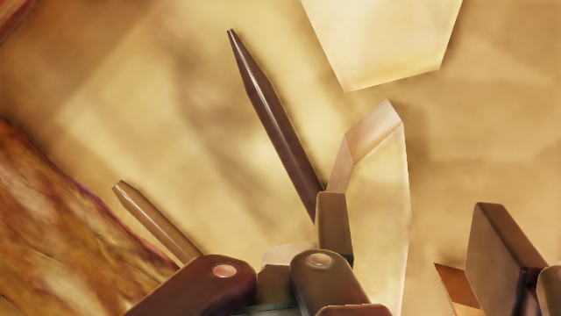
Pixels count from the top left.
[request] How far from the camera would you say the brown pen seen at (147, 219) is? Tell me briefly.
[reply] About 21.4 centimeters.
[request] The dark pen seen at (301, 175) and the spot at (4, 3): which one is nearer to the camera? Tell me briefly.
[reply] The spot at (4, 3) is nearer the lens.
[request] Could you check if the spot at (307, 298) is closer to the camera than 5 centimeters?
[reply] No
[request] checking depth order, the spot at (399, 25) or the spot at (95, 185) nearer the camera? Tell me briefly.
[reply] The spot at (399, 25), it seems.
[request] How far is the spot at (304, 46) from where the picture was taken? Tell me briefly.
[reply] I'd say 20.3 centimeters.
